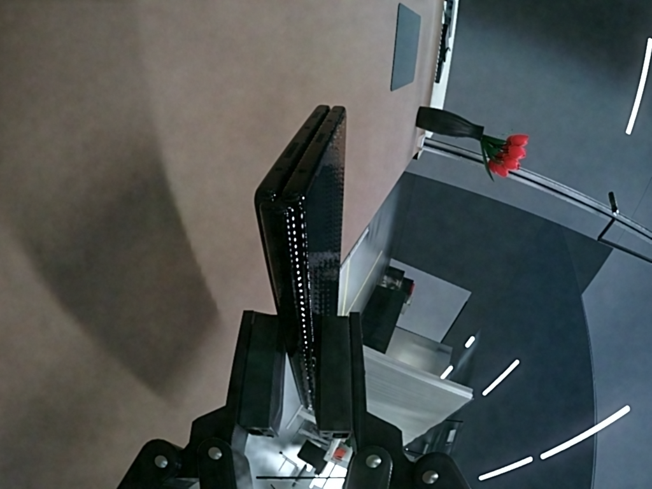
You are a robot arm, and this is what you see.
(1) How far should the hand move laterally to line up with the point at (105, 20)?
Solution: 81 millimeters to the left.
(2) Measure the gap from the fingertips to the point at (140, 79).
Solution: 137 millimeters.
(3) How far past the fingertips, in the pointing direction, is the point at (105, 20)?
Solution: 51 millimeters.
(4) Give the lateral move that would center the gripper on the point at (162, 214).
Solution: 81 millimeters to the left.
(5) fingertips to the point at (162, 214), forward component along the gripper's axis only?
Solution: 55 millimeters.
